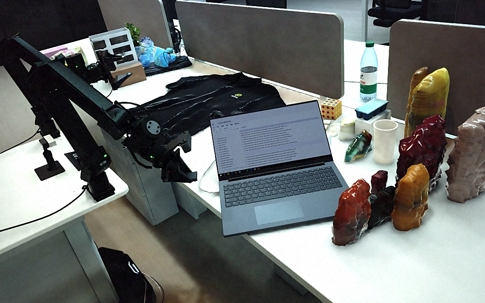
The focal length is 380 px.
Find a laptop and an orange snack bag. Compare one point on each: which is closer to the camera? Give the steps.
Laptop: at (257, 187), depth ≈ 106.8 cm
Orange snack bag: at (411, 189), depth ≈ 81.8 cm
Compare the depths: 81.8 < 106.8
Closer to the camera: orange snack bag
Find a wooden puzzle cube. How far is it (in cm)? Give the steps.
Pixel: (335, 111)
Opposite edges: (321, 109), (341, 109)
Apparent size = 341 - 321 = 20 px
True size ≈ 7.8 cm
Distance from the camera = focal length * true size / apparent size = 380 * 7.8 / 20 = 148.2 cm
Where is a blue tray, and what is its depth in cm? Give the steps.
Pixel: (376, 108)
Opposite edges: (357, 117), (386, 100)
Apparent size = sqrt((386 - 357)^2 + (117 - 100)^2) = 34 px
True size ≈ 11.1 cm
Distance from the camera = focal length * true size / apparent size = 380 * 11.1 / 34 = 124.1 cm
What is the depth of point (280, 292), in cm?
166.5
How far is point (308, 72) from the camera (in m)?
1.537
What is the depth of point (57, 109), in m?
1.029
